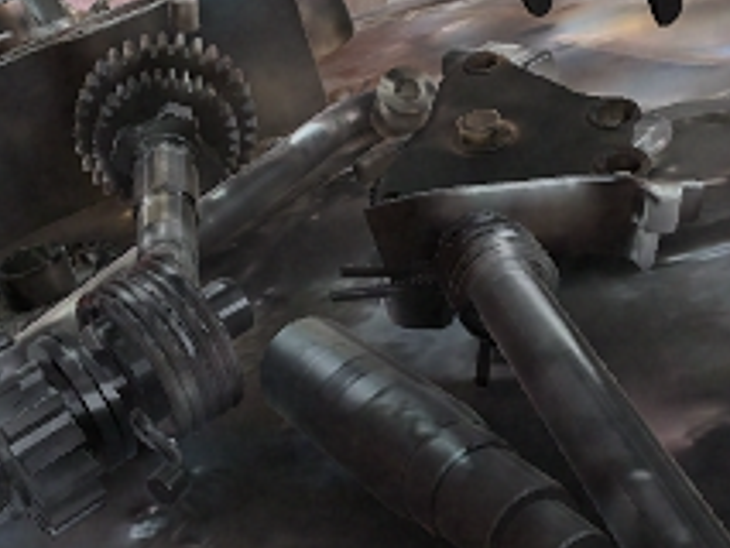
### the depth at the stepped metal cylinder seen at (478, 494)? A rough figure will do. Spell it out.
Nineteen centimetres.

### Would you say the surface at (18, 114) lies more than 24 centimetres from where the camera is? Answer yes or no.
Yes.

### Judging from the image, how far is the stepped metal cylinder seen at (478, 494) from the surface at (18, 114)? A rough figure will do. Spell it out.
Twenty-eight centimetres.

### If I drew a straight line from the surface at (371, 217) to the surface at (498, 457), how long would it be? A rough figure will do. Spell it out.
Eight centimetres.

### distance from the surface at (563, 94) to the surface at (159, 303)? A rough figure will do. Spell it out.
Thirteen centimetres.

### Guess how far the surface at (498, 457) is from the lens. A rough figure will do. Spell it out.
Twenty centimetres.

### I need to know which is nearer the camera, the surface at (563, 94) or the surface at (371, 217).
The surface at (371, 217).

### Which one's further back, the surface at (282, 80) or the surface at (159, 303)?
The surface at (282, 80).

